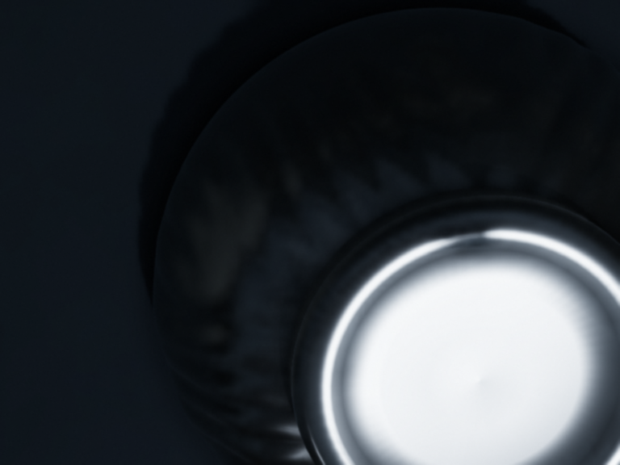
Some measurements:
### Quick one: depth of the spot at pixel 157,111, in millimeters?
The spot at pixel 157,111 sits about 136 mm away.

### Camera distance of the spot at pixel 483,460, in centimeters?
Roughly 10.0 cm.

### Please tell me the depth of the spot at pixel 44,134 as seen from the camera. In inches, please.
5.4 in.

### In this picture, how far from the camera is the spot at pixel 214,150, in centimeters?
That's 11.7 cm.

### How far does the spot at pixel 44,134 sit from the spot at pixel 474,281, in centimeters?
Estimated: 9.5 cm.

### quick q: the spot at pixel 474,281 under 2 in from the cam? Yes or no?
No.

